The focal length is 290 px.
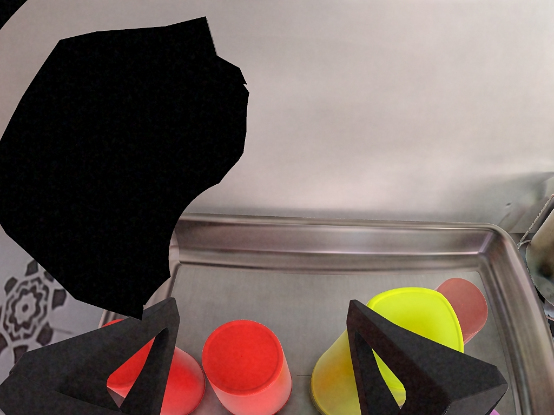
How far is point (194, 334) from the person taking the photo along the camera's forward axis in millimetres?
270

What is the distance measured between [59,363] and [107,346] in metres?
0.02

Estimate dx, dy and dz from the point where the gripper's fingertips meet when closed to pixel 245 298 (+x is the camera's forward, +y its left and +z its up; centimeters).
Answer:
(18.0, 2.8, -5.3)

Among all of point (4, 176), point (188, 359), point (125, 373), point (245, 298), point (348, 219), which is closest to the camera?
point (4, 176)

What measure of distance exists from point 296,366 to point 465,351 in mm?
190

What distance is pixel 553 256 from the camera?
0.803 ft

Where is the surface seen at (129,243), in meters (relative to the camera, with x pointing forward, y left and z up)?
(0.016, 0.009, -0.002)

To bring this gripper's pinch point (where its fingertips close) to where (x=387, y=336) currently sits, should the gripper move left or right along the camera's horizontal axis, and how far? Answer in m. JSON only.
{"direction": "right", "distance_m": 0.040}

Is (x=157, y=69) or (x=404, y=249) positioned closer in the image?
(x=157, y=69)

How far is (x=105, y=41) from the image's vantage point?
0.52 inches

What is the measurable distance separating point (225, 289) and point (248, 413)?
0.14 meters

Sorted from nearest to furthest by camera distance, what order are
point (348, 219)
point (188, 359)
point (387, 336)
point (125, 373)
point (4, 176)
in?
point (4, 176)
point (387, 336)
point (125, 373)
point (188, 359)
point (348, 219)

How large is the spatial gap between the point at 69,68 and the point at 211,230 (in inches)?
12.93

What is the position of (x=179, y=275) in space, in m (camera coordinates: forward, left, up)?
(0.319, 0.114, -0.080)

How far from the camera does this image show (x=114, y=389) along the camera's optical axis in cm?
13.9

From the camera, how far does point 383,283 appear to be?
0.31m

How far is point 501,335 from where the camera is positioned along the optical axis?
251 mm

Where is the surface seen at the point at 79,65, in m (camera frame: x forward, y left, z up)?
(0.014, 0.012, 0.009)

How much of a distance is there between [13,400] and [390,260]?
365mm

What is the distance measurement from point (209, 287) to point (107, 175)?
1.029ft

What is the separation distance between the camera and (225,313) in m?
0.29

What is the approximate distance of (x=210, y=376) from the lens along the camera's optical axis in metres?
0.15

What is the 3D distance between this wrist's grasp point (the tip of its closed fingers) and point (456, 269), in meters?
0.32

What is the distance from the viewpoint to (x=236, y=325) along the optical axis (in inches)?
6.91

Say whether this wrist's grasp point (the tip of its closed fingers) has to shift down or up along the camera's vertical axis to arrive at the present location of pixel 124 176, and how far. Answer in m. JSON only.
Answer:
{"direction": "up", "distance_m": 0.049}

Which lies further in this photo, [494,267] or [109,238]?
[494,267]

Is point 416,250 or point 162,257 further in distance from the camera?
point 416,250
